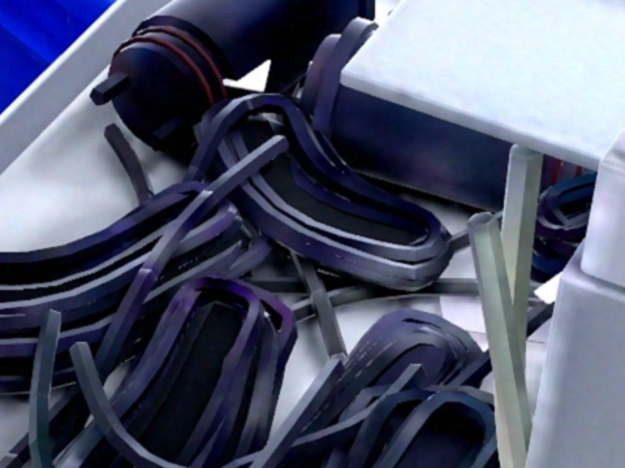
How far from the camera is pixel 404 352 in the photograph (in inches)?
27.85

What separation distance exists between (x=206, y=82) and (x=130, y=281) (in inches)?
3.22

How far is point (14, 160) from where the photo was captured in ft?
2.574

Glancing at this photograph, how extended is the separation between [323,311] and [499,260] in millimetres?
257

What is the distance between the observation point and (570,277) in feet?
1.435

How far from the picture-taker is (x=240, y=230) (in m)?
0.743

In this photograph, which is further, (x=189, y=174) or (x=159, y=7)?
(x=159, y=7)

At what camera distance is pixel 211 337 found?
70.7cm

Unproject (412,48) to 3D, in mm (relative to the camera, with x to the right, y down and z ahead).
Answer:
(17, -32, 464)

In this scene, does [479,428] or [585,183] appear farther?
[585,183]

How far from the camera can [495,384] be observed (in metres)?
0.485

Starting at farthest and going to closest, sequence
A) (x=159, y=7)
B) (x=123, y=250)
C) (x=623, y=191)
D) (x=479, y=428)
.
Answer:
(x=159, y=7) > (x=123, y=250) > (x=479, y=428) > (x=623, y=191)

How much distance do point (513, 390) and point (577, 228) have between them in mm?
261

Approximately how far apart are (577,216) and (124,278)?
129 mm

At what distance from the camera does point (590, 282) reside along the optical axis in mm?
436

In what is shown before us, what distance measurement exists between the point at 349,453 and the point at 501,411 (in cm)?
17.4

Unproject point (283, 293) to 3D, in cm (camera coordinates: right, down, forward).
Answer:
(-0.8, 1.6, 74.3)

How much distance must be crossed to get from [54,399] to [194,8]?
13.6 centimetres

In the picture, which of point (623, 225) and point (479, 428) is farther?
point (479, 428)

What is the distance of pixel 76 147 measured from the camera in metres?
0.792

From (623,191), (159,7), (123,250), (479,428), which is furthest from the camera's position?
(159,7)

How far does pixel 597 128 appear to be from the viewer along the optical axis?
17.71 inches

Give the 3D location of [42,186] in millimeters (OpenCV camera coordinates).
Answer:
(-77, -14, 776)
